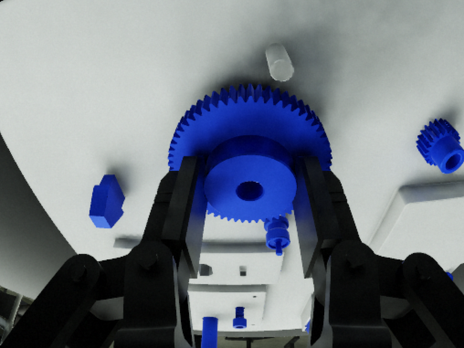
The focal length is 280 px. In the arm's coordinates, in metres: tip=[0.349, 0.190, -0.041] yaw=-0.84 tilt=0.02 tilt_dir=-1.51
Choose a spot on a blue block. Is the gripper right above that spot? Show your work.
Blue block: at (110, 211)
Going straight down, the gripper lands at: (249, 163)
Gap right in the picture ≈ -0.068 m
Gap up in the picture ≈ -0.031 m
Picture right, in the arm's axes = (cos(yaw), sin(yaw)) = (cos(-0.84), sin(-0.84)) = (0.667, -0.745)
Picture up, in the arm's axes = (-sin(yaw), cos(yaw)) = (0.745, 0.667)
Move = gap right * picture right + gap up * picture up = -0.068 * (0.667, -0.745) + (-0.031) * (0.745, 0.667) = (-0.068, 0.030) m
Target = tip + move = (0.349, 0.190) + (-0.068, 0.030) = (0.281, 0.220) m
Length of the move = sqrt((-0.068)^2 + 0.030^2) = 0.074 m
Lined up (within 0.02 m)? 0.074 >= 0.02, so no
